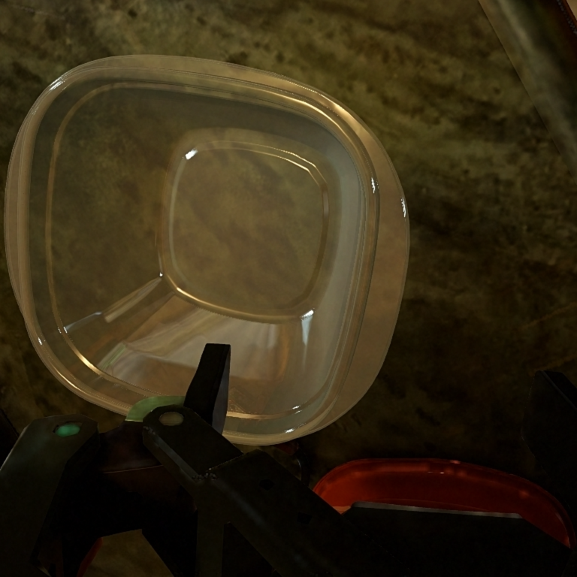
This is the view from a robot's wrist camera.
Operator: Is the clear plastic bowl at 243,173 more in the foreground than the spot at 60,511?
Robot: no
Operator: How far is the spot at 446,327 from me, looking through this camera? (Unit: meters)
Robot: Somewhere near 0.299 m.
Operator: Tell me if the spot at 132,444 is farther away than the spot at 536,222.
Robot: no
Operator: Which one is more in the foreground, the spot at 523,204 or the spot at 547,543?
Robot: The spot at 547,543, I think.
